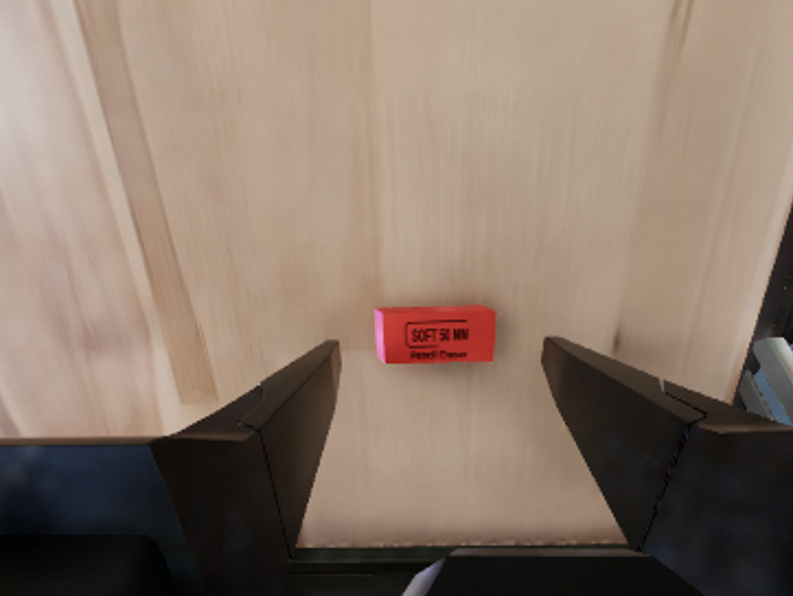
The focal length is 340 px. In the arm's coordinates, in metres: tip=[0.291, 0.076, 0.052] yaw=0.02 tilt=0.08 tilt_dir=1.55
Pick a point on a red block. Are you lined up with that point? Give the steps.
Red block: pixel (465, 342)
Where the gripper would land: (435, 340)
Gap right in the image ≈ 0.011 m
Gap up in the image ≈ -0.001 m
Image right, in the arm's axes = (cos(yaw), sin(yaw)) = (cos(0.02), sin(0.02)) = (1.000, 0.020)
Image up, in the arm's axes = (-sin(yaw), cos(yaw)) = (-0.020, 1.000)
Move = gap right × image right + gap up × image up = 0.011 × (1.000, 0.020) + (-0.001) × (-0.020, 1.000) = (0.011, -0.001) m
New position = tip + move = (0.291, 0.076) + (0.011, -0.001) = (0.302, 0.075) m
Length of the move = √(0.011² + (-0.001)²) = 0.011 m
Lined up (within 0.02 m)? 0.011 < 0.02, so yes
